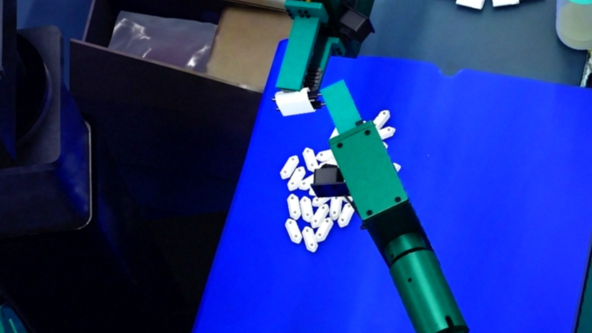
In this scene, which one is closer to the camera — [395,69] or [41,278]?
[41,278]

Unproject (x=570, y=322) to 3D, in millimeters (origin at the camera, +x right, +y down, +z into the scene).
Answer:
(298, 169, 1750)

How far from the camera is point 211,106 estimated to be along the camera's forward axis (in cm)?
231.9

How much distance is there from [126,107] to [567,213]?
0.81 m

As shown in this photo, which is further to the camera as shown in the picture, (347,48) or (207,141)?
(207,141)

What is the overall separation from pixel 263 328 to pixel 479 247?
0.26m

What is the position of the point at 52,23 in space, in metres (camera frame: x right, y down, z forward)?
(-0.442, -0.259, 2.934)

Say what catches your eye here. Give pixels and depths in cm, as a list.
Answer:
- small white slab [345, 215]: 184.6 cm
- white housing [293, 101]: 152.1 cm

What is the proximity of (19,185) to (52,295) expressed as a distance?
0.805ft

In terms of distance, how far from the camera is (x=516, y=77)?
190.3 cm

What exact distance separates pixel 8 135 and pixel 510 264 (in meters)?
0.71

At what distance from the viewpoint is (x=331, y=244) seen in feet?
6.03

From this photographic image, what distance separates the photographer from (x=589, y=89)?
6.162 feet

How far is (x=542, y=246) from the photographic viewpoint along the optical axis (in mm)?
1797

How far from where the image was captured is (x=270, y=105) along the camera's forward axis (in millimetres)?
1931

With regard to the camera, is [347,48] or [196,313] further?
[196,313]

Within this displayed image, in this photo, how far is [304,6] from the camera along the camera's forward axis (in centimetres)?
152.4

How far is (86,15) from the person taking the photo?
293.3cm
